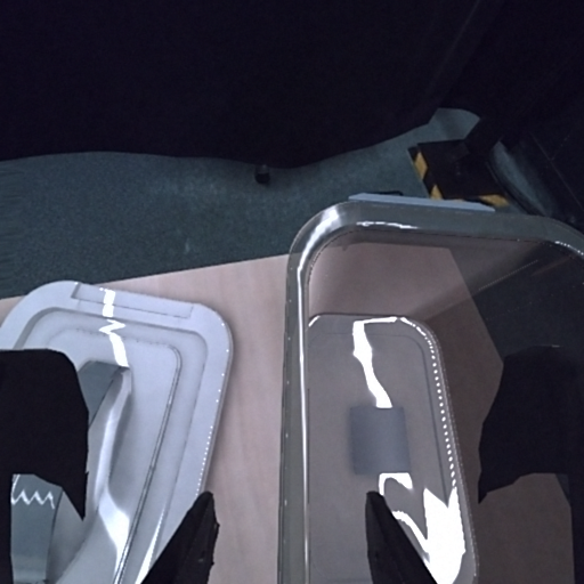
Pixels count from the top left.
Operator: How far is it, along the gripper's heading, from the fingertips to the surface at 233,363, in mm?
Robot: Approx. 125 millimetres
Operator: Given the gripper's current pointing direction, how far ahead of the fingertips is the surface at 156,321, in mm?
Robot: Approx. 132 millimetres
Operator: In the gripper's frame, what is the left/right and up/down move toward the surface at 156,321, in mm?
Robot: 106 millimetres left, 3 millimetres up
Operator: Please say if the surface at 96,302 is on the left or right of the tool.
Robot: Left
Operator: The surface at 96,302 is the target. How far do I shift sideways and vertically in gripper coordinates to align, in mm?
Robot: 153 millimetres left, 17 millimetres up
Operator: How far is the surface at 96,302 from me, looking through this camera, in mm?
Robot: Approx. 217 millimetres
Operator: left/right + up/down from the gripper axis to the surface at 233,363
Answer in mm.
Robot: 47 millimetres left, 32 millimetres down
